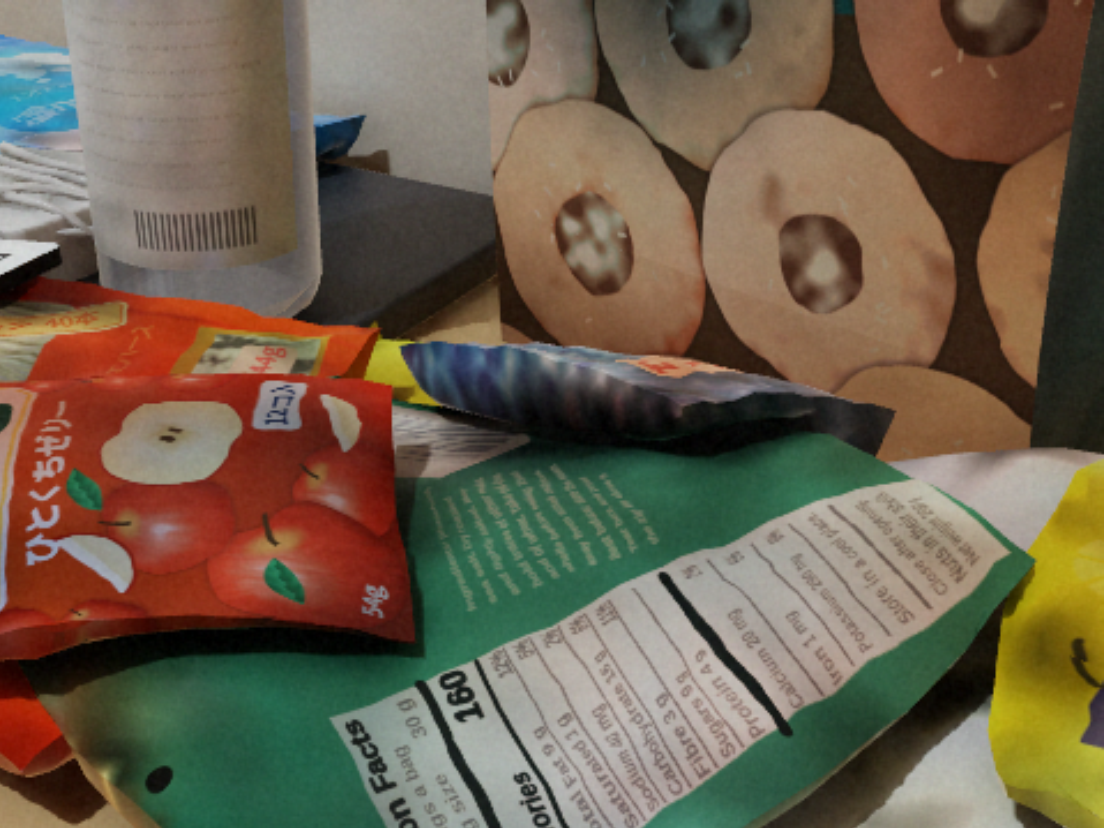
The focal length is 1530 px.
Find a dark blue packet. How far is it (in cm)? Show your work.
Pixel: (535, 386)
Edges: (408, 367), (889, 427)
Span in pixels = sqrt((889 - 408)**2 + (427 - 367)**2) = 485 px
Actual span ~ 13.2 cm
Depth = focal length * actual span / span in pixels = 1530 * 13.2 / 485 = 41.6 cm
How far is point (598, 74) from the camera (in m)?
0.471
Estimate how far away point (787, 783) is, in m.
0.305
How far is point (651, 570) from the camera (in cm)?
33.6
